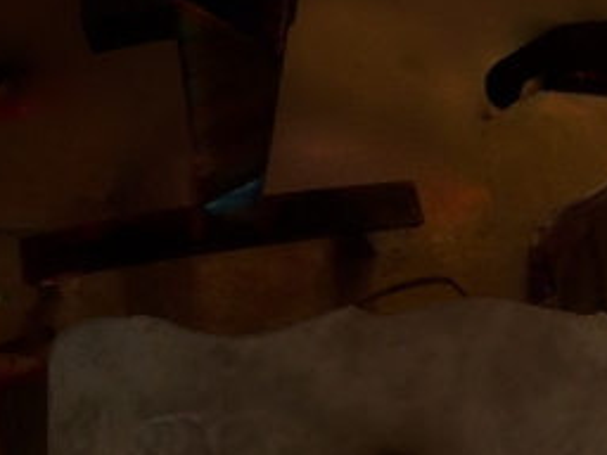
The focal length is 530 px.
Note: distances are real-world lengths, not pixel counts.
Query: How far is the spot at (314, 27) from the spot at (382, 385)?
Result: Roughly 96.3 cm.
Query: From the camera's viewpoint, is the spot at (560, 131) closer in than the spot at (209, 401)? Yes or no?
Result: no
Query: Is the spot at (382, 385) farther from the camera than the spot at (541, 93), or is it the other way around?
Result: The spot at (541, 93), by depth.
